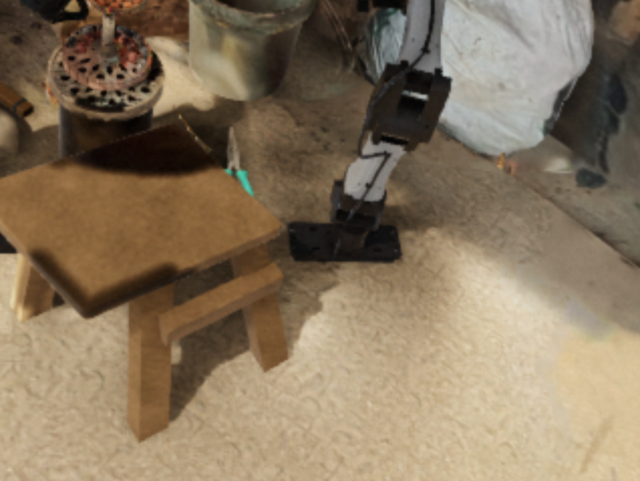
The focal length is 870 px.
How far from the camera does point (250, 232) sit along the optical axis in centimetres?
118.1

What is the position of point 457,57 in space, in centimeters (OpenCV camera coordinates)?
(26.5, -35.2, 164.9)

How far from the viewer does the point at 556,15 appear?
5.347ft

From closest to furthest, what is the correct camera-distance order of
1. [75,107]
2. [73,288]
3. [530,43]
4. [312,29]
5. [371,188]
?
[73,288], [75,107], [371,188], [530,43], [312,29]

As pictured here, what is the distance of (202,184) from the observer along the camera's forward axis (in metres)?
1.212

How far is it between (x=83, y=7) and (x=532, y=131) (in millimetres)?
931

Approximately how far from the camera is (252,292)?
4.059 ft

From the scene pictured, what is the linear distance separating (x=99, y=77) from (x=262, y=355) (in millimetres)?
478

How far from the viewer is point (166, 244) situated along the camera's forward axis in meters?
1.142

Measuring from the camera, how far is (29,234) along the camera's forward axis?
1.108 metres

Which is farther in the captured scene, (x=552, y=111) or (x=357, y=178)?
(x=552, y=111)

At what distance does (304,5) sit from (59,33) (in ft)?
1.571

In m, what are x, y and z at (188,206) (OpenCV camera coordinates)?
(-0.175, -0.046, 1.185)

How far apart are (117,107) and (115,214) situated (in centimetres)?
21.0

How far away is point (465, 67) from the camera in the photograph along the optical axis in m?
1.642

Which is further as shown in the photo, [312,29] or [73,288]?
[312,29]

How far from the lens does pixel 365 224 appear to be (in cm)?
147.3
